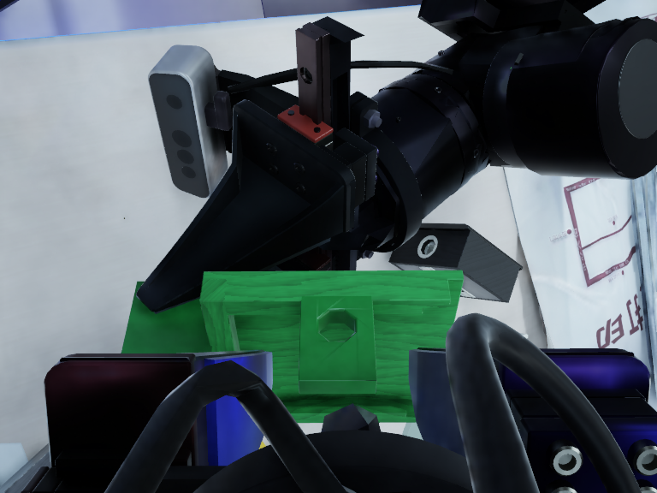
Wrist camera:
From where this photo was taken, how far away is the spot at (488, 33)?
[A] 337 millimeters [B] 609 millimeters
A

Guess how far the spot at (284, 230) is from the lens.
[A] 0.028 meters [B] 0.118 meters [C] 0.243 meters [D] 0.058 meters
C

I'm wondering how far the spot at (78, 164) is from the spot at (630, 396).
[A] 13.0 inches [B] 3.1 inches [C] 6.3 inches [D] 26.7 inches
A

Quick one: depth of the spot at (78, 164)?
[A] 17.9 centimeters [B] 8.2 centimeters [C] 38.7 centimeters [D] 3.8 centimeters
C

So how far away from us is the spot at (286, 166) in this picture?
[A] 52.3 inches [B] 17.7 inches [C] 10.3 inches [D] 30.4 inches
C

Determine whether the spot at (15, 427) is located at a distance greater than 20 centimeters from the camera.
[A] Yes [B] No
A

